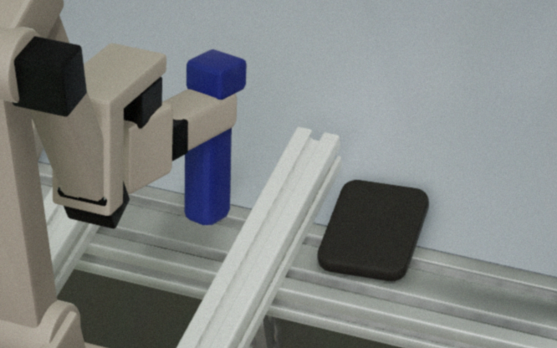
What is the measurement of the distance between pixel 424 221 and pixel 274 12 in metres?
0.237

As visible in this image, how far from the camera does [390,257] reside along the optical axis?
1278 millimetres

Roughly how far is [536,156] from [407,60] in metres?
0.130

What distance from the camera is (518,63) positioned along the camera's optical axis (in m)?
1.411

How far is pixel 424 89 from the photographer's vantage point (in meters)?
1.400

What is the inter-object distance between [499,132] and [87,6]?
32.9 cm

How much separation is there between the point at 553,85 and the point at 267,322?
2.773 ft

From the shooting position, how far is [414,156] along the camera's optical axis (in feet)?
4.444

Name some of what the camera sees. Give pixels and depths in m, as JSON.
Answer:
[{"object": "flat black block", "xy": [366, 245], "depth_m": 1.287}]

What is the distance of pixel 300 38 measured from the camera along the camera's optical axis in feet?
4.754

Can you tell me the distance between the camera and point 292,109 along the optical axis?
4.586 feet

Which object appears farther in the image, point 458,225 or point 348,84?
point 348,84

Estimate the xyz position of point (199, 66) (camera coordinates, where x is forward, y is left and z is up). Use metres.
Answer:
(1.208, 0.046, 0.063)

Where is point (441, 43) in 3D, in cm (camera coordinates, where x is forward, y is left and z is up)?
(143.3, -11.4, 9.1)

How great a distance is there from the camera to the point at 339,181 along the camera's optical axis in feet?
4.409

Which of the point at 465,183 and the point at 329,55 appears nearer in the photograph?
the point at 465,183

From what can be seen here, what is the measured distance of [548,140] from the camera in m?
1.354
